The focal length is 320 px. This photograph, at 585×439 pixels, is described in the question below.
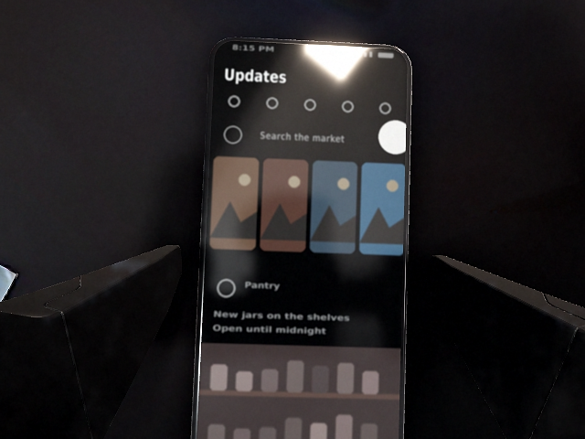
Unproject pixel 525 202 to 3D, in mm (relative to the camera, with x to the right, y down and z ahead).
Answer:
(91, -7, 125)

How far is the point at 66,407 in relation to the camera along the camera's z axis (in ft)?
0.199

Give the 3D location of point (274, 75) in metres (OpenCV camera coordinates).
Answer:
(-0.006, -0.052, 0.115)

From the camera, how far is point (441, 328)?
12.3cm

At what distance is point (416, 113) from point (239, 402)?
126 mm

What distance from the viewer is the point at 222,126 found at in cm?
11.4

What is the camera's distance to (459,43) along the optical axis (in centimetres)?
12.7

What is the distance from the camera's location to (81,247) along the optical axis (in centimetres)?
12.0

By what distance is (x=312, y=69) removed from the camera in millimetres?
116

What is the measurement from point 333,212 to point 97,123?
0.096 metres

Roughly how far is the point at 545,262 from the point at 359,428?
95 mm

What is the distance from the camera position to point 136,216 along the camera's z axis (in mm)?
121

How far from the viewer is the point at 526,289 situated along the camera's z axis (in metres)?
0.080

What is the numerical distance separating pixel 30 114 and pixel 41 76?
15mm
